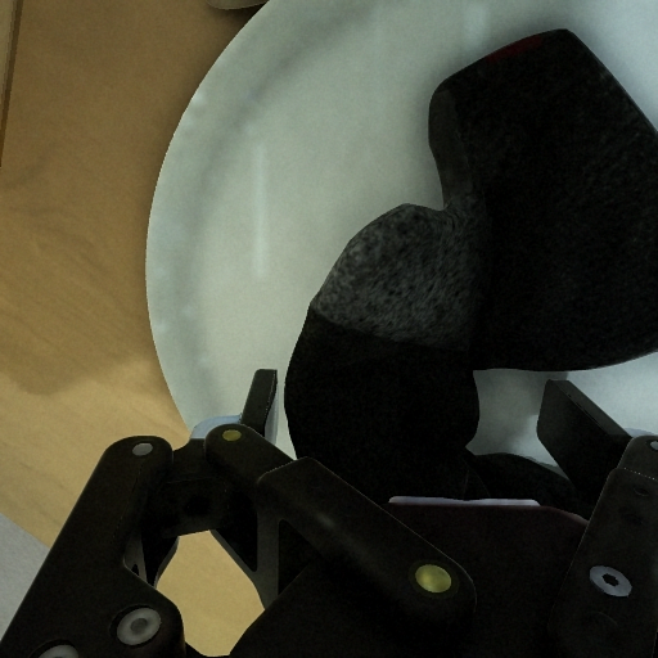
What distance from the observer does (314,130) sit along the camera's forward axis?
0.15 m

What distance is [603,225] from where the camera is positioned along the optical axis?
0.13 metres

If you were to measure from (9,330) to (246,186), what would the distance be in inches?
7.16

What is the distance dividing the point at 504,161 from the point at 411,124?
0.03m

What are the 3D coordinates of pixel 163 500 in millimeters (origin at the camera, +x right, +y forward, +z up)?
(-35, 103, -37)

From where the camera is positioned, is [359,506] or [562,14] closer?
[359,506]

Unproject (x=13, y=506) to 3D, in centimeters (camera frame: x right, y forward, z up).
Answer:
(-23.5, 35.9, -13.3)

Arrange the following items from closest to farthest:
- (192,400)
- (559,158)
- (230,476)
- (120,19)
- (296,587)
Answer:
(296,587)
(230,476)
(559,158)
(120,19)
(192,400)

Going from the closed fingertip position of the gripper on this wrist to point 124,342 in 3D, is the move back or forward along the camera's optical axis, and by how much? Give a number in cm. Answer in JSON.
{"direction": "forward", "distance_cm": 6.7}

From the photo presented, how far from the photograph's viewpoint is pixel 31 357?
10.50 inches

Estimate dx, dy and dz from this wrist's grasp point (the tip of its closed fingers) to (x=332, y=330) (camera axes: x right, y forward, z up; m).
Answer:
(-0.026, -0.057, 0.018)

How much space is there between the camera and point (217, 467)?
0.343 feet

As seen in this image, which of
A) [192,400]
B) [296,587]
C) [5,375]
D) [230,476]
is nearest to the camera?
[296,587]

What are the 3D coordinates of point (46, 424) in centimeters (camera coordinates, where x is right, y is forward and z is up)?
(-17.1, 29.3, -5.8)

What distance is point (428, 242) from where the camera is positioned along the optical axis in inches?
4.33

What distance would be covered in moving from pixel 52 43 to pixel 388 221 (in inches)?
6.16

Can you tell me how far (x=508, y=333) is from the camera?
148 mm

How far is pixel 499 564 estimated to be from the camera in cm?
8.0

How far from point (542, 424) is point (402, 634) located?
0.11 metres

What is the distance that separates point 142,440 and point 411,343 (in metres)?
0.07

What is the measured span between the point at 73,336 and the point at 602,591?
248 mm

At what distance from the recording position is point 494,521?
89mm

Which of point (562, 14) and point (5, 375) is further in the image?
point (5, 375)

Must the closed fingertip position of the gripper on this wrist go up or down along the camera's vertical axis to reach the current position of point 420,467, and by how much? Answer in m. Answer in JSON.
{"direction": "down", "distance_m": 0.023}

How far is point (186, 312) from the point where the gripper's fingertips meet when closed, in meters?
0.09

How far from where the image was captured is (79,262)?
0.22 m

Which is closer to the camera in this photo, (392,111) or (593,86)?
(593,86)
